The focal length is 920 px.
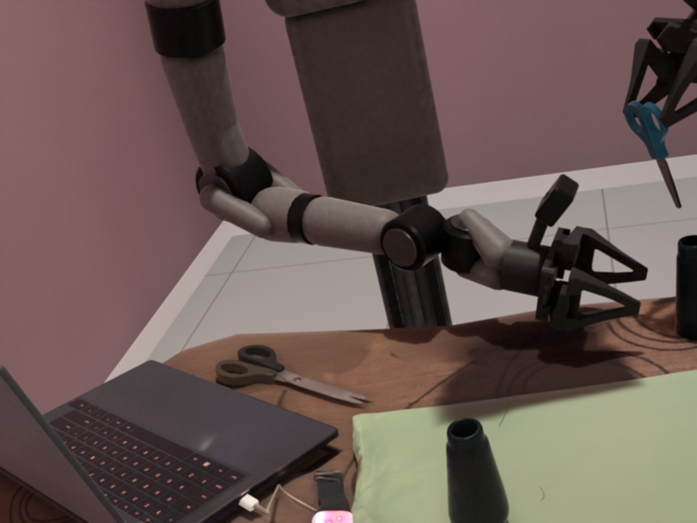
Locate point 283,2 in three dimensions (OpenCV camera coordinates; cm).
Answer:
(-7.9, -31.5, 112.2)

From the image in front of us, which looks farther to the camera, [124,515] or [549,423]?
[549,423]

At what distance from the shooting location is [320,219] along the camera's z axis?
111.3 cm

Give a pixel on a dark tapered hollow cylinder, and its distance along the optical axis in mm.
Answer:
(465, 450), 715 mm

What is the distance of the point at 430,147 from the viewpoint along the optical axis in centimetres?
123.1

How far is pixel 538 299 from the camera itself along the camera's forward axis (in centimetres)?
96.1

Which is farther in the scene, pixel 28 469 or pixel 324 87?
pixel 324 87

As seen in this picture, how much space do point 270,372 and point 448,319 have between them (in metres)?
0.510

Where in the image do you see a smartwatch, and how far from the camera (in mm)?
(332,501), 822 mm

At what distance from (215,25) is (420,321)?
60.2 centimetres

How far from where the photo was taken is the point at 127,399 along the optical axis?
1.032 m

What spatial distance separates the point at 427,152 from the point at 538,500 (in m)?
0.570

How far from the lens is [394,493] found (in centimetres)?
83.0

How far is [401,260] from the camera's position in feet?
3.442

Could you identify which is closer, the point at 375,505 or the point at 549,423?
the point at 375,505

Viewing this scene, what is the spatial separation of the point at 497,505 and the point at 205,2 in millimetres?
659

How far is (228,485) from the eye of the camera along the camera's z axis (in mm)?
838

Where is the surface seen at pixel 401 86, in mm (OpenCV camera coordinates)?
(68, -226, 1195)

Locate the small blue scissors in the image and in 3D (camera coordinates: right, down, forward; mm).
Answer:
(654, 137), at (305, -124, 918)

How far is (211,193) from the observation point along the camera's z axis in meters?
1.174

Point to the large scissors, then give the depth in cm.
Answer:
[261, 365], 106.9 cm

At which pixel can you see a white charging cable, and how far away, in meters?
(248, 500), 0.819 meters
